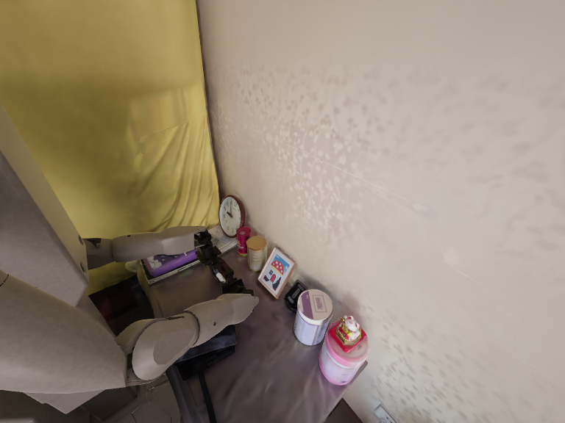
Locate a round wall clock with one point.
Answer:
(232, 205)

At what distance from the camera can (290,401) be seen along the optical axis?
682 millimetres

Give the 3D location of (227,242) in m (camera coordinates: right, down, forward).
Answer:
(-0.324, 0.185, 1.237)

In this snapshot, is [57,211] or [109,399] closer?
[57,211]

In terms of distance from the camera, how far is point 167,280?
3.385 ft

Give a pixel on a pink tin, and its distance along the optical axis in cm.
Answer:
[328,369], 70.2 cm

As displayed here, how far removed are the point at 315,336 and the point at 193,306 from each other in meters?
0.472

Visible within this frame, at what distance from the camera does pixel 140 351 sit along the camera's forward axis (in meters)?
0.411

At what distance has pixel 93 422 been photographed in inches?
30.82

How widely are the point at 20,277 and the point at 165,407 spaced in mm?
774

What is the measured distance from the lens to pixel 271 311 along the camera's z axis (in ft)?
3.062

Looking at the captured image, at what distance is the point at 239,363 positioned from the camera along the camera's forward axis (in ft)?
2.489

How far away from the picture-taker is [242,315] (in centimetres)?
73.6

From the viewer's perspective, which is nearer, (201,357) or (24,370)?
(24,370)

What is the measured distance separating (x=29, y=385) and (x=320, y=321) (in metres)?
0.666

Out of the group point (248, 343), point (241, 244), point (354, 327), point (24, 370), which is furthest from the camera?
point (241, 244)

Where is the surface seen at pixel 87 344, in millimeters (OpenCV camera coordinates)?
(-311, 213, 334)

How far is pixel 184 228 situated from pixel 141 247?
17.2cm

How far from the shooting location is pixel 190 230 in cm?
90.2
